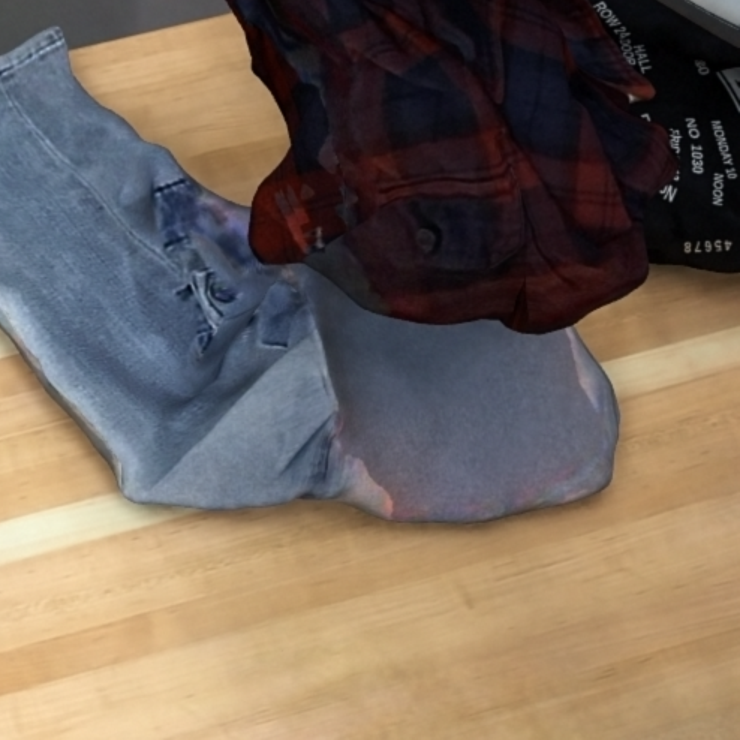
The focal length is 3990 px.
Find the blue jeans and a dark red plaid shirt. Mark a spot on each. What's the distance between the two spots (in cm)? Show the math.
Blue jeans: at (235, 348), depth ≈ 227.5 cm
Dark red plaid shirt: at (460, 213), depth ≈ 209.2 cm
Difference across the image ≈ 12.8 cm
Depth difference = 227.5 - 209.2 = 18.3 cm
Straight-line distance = sqrt(difference across the image^2 + depth difference^2) = sqrt(12.8^2 + 18.3^2) = 22.3 cm
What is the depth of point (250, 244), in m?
2.20
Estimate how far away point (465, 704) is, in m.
2.24
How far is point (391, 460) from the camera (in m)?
2.27
